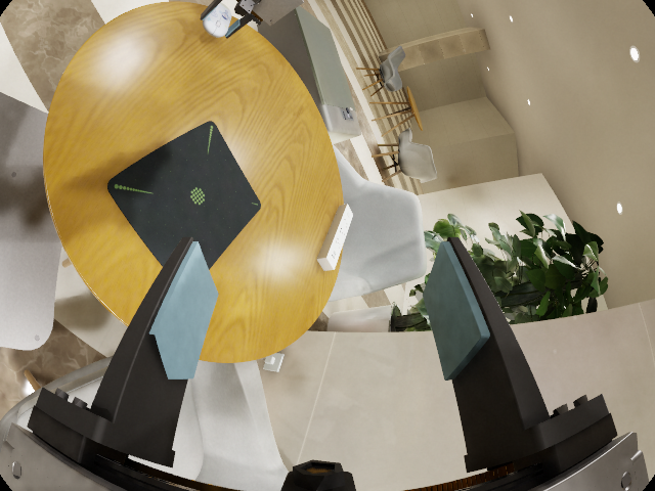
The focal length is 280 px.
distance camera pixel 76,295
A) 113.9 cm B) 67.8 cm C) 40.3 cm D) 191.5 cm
B) 67.8 cm
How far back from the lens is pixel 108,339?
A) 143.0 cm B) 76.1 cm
B) 76.1 cm
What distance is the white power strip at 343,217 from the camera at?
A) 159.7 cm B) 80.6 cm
B) 80.6 cm
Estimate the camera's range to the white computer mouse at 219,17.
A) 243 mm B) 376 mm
B) 376 mm
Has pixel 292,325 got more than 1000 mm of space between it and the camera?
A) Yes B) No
B) No
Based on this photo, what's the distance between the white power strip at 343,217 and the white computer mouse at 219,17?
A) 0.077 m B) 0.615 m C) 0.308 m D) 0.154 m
B) 0.615 m
